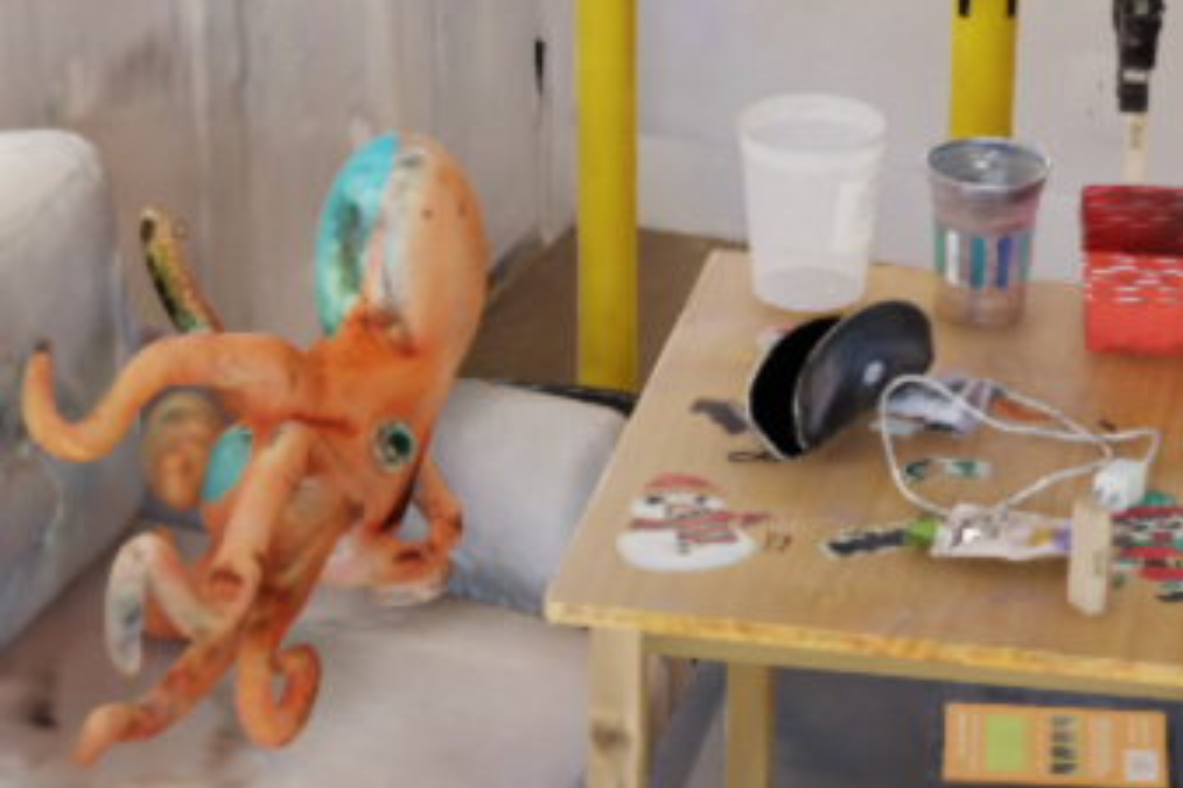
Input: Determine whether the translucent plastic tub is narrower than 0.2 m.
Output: Yes
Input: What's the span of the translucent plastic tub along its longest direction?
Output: 0.17 m
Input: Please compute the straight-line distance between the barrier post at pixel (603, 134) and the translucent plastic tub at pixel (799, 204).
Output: 1.21 m
